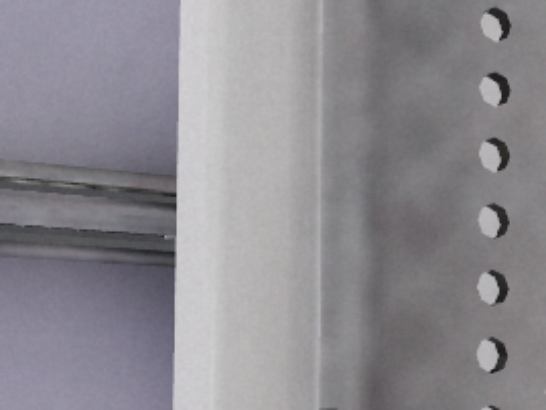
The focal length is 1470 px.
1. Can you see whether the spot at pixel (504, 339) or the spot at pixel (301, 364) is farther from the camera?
The spot at pixel (504, 339).
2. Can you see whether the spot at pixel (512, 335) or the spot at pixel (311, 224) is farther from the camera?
The spot at pixel (512, 335).
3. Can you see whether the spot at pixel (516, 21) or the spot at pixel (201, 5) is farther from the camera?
The spot at pixel (516, 21).
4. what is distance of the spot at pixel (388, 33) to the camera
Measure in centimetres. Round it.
About 21 cm.
